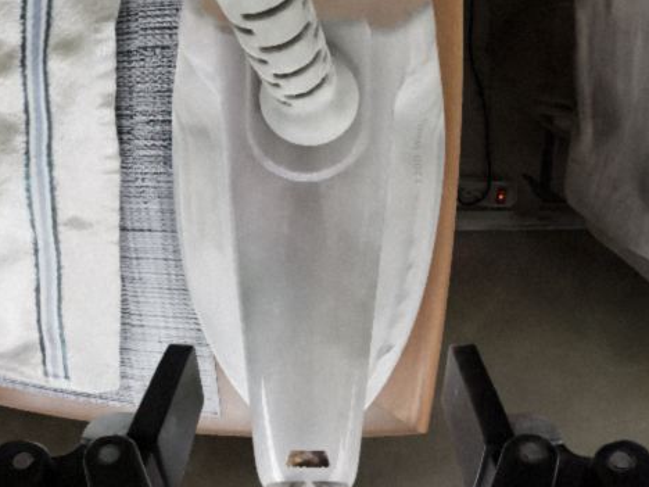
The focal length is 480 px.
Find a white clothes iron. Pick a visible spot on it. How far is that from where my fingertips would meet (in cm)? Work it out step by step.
Where the fingertips would meet: pixel (321, 358), depth ≈ 13.2 cm
White clothes iron: pixel (347, 78), depth ≈ 8.5 cm
Forward = object depth − fingertip depth = 8.5 − 13.2 = -4.7 cm
Right of the fingertips ≈ 0.5 cm
Down from the fingertips ≈ -6.7 cm
Straight-line distance = √(forward² + right² + down²) = √((-4.7)² + 0.5² + (-6.7)²) = 8.2 cm
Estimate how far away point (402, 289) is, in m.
0.203
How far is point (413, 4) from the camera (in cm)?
11.4
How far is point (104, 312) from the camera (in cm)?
24.3
